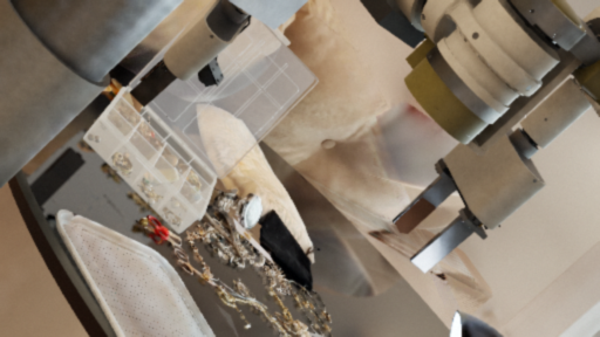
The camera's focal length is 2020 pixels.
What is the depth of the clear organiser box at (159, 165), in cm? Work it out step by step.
Physical size ≈ 18.9 cm
Edge pixels: (104, 110), (205, 211)
Apparent size = √((205 - 104)² + (211 - 110)²) = 143 px
Depth = focal length · physical size / apparent size = 2020 · 18.9 / 143 = 267.0 cm
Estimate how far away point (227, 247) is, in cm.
265.8
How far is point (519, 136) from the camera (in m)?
2.363
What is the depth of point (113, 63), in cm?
208.2
